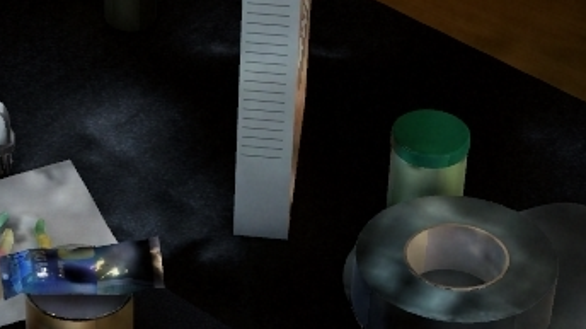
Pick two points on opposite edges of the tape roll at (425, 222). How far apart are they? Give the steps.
True size ≈ 15.5 cm
Edge pixels: (354, 262), (558, 262)
Apparent size = 558 − 354 = 204 px
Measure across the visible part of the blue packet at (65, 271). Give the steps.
True size ≈ 12.0 cm
Edge pixels: (1, 278), (161, 263)
Apparent size = √((161 − 1)² + (278 − 263)²) = 161 px
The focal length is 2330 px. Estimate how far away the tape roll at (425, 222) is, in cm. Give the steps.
Distance = focal length × true size ÷ apparent size = 2330 × 15.5 ÷ 204 = 177.0 cm
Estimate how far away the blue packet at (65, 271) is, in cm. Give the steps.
Distance = focal length × true size ÷ apparent size = 2330 × 12.0 ÷ 161 = 173.7 cm
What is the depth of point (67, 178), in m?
1.937
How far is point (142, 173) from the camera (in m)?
1.945
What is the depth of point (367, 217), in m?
1.895
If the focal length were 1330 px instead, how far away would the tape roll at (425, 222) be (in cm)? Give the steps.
Distance = focal length × true size ÷ apparent size = 1330 × 15.5 ÷ 204 = 101.1 cm
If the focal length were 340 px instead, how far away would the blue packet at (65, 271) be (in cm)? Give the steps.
Distance = focal length × true size ÷ apparent size = 340 × 12.0 ÷ 161 = 25.3 cm
